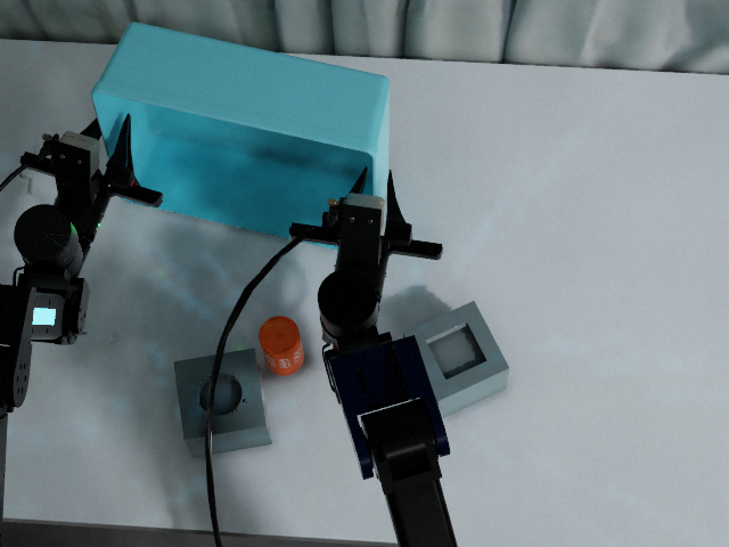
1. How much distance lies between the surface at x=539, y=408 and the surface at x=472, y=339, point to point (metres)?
0.12
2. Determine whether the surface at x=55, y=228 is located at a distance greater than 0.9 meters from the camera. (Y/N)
Y
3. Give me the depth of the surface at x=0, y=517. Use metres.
1.68
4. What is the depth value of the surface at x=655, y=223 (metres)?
2.05
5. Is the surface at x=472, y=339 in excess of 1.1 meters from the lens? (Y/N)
Y
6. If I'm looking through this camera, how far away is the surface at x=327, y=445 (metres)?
1.96
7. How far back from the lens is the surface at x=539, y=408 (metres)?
1.97
